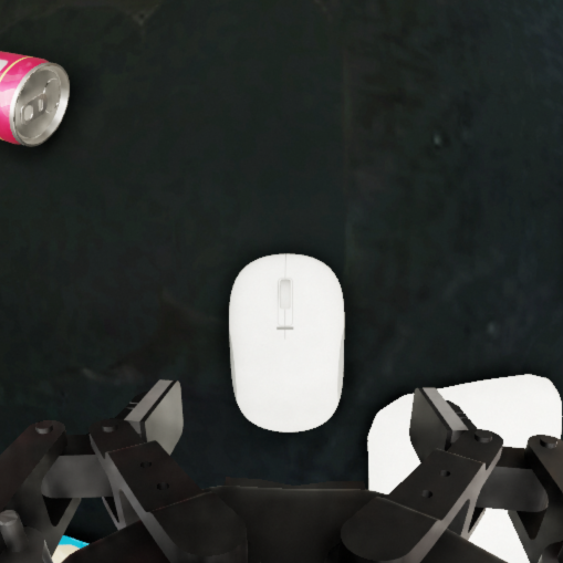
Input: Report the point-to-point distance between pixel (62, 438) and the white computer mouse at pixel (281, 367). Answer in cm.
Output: 11.8
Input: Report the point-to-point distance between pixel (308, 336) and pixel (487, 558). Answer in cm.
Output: 14.6
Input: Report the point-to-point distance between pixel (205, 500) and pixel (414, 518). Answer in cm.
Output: 3.5
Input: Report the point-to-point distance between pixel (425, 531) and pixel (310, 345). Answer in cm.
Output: 14.4
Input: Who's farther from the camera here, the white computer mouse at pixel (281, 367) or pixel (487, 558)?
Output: white computer mouse at pixel (281, 367)
